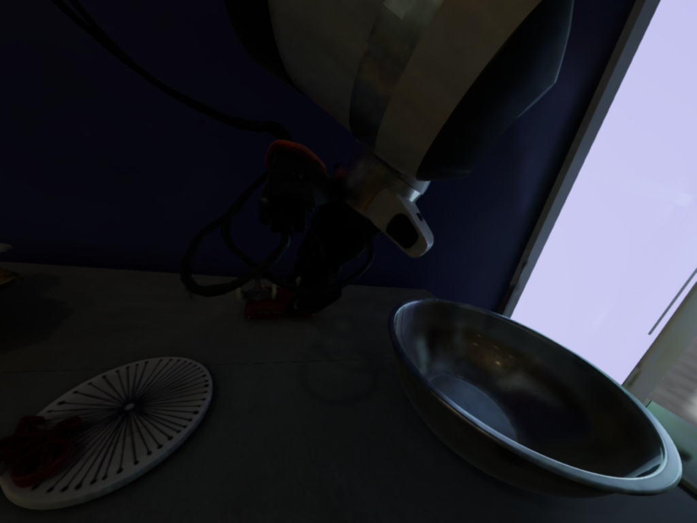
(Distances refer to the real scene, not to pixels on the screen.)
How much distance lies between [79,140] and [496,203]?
79.5 cm

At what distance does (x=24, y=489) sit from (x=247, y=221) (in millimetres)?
348

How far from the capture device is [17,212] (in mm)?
314

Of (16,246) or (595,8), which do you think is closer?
(16,246)

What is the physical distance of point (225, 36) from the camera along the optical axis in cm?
30.8

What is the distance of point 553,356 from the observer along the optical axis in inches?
8.84

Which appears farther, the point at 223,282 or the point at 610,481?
the point at 223,282

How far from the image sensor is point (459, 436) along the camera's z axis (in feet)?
0.444

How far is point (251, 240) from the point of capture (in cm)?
41.2

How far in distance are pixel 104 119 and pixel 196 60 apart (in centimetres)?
15.8

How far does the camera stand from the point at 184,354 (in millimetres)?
222

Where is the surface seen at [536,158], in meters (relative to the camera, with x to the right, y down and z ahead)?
(0.459, -0.252, 0.515)

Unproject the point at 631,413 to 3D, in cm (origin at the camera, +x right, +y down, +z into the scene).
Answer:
(21.1, 11.4, 15.8)

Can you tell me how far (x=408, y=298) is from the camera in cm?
45.7

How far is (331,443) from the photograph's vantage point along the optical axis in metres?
0.166

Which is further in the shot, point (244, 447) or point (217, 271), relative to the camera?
point (217, 271)

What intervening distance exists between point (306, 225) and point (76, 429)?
356 mm
